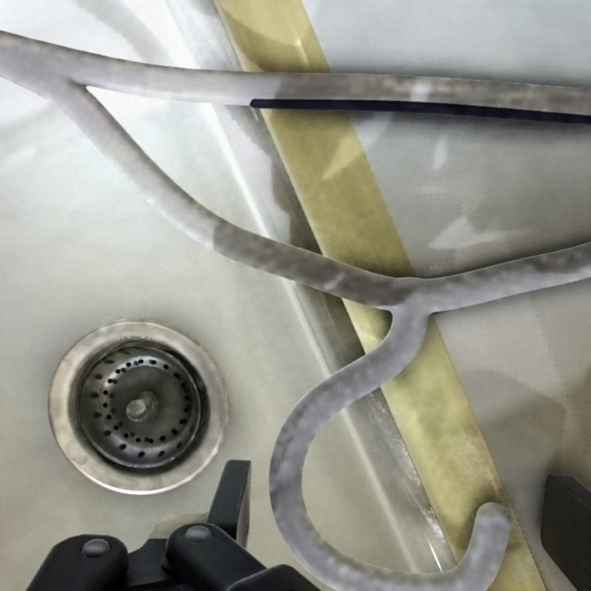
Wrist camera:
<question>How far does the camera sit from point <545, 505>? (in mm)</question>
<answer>~151 mm</answer>
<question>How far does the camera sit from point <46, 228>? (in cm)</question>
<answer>~32.4 cm</answer>
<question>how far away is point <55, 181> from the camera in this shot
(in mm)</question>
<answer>~320 mm</answer>
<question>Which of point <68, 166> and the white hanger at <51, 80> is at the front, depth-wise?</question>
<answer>the white hanger at <51, 80></answer>
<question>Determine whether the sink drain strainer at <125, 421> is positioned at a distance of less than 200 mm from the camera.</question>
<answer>no</answer>
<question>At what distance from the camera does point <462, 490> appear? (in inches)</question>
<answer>~6.3 in</answer>
